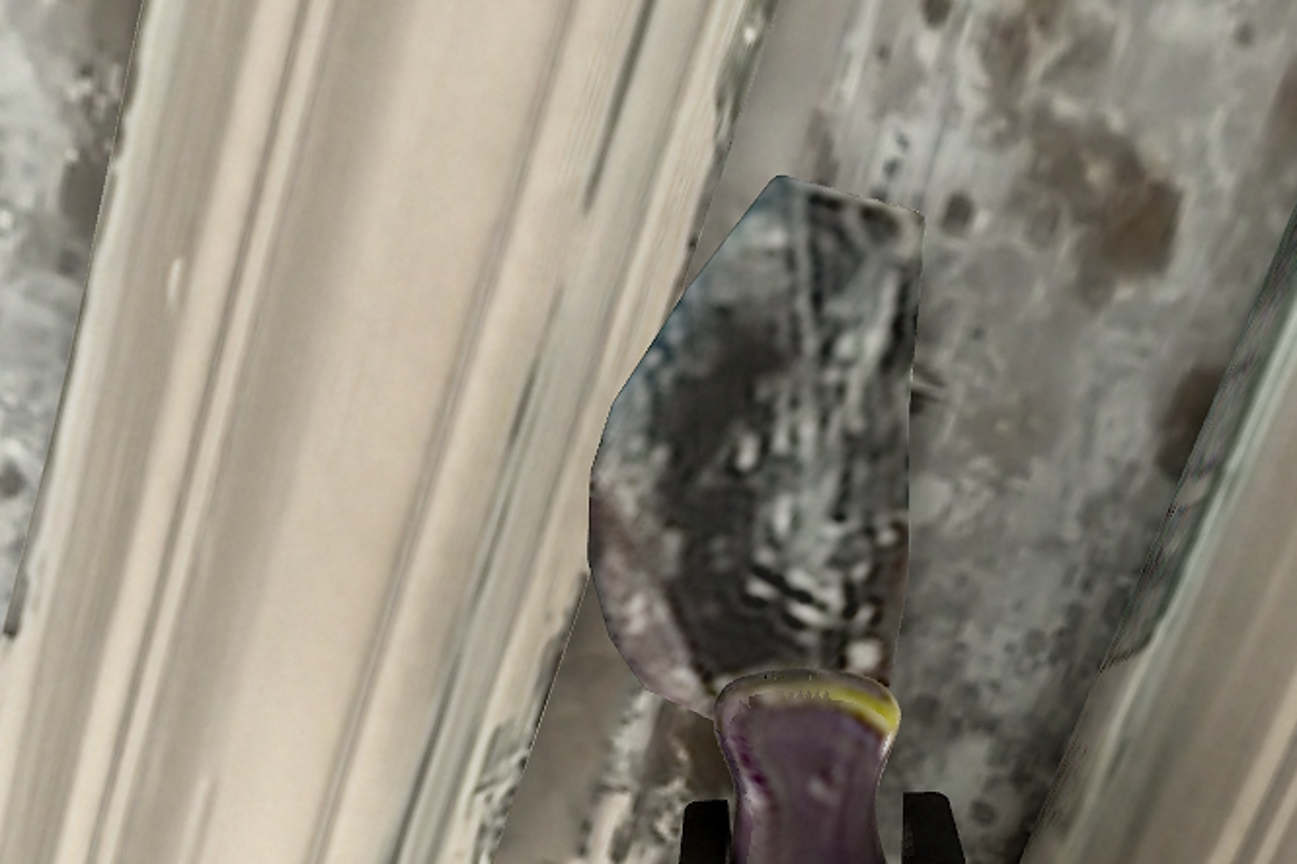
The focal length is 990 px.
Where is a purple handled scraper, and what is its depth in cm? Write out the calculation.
Location: (753, 433)
Opposite edges: (602, 613), (902, 609)
Apparent span = sqrt((902 - 602)^2 + (613 - 609)^2) = 300 px
Actual span ≈ 5.0 cm
Depth = focal length * actual span / apparent span = 990 * 5.0 / 300 = 16.5 cm
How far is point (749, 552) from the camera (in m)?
0.162
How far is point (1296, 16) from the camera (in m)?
0.190
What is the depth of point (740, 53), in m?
0.190
